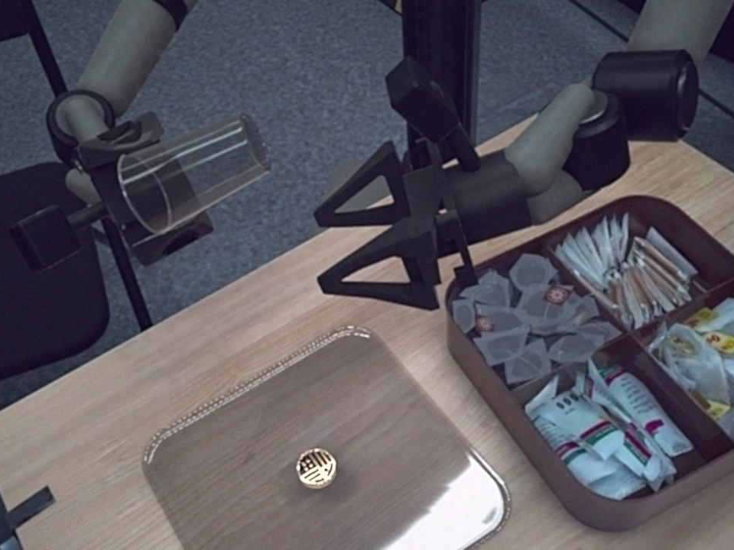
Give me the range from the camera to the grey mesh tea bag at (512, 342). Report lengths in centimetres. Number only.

71.2

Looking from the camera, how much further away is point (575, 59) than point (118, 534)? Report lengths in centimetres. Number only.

136.7

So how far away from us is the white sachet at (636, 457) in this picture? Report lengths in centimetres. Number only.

64.9

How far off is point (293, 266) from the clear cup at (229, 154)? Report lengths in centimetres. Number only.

31.1

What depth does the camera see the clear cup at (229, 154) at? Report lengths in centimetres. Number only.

56.0

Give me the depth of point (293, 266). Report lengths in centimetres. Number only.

86.2

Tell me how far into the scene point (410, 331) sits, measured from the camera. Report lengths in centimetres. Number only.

79.7

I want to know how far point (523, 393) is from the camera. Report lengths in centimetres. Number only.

69.3

